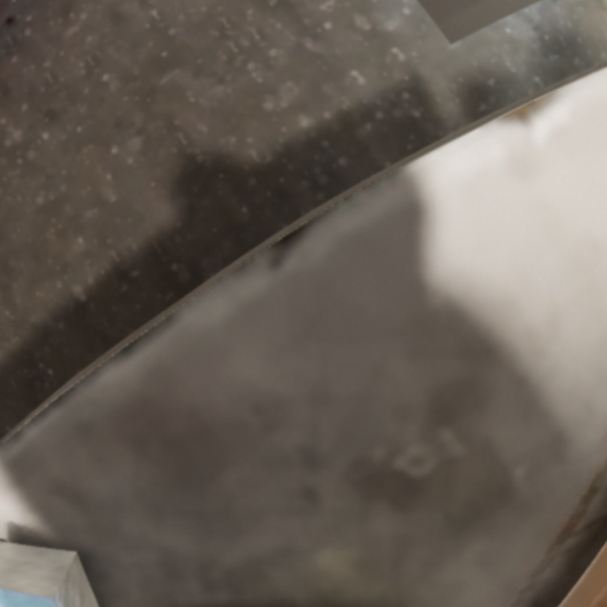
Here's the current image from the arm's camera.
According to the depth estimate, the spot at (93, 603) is 0.11m from the camera.
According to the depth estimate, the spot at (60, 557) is 0.10m from the camera.
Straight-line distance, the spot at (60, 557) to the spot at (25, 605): 0.02m.
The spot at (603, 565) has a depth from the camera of 0.10m.
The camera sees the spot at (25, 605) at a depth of 0.09m.
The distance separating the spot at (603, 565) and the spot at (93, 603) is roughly 0.15m.
